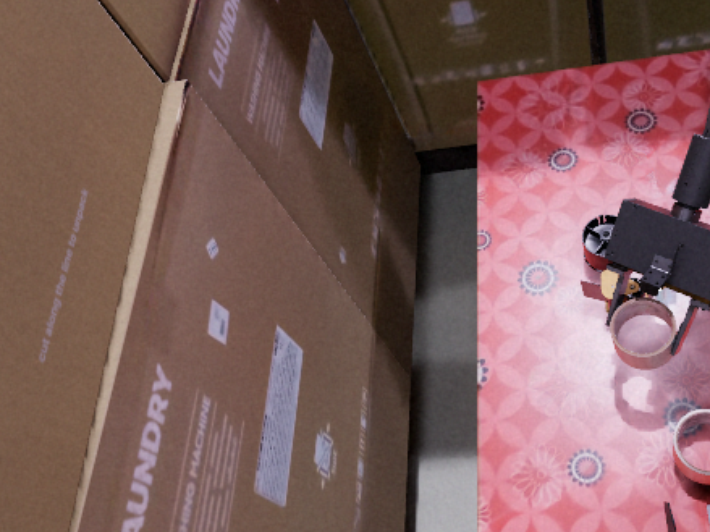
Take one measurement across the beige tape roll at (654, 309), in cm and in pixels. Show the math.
Physical size ≈ 9.6 cm
Edge pixels: (643, 297), (643, 370)
Size in the image = 370 − 297 = 73 px
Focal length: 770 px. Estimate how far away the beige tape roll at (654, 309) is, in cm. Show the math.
Distance from the camera = focal length × physical size / size in the image = 770 × 9.6 / 73 = 101.3 cm
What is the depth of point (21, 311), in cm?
66.5
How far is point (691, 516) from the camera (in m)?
1.00
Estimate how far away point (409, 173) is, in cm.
201.5
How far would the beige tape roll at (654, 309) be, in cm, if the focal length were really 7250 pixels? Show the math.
Distance from the camera = focal length × physical size / size in the image = 7250 × 9.6 / 73 = 953.4 cm
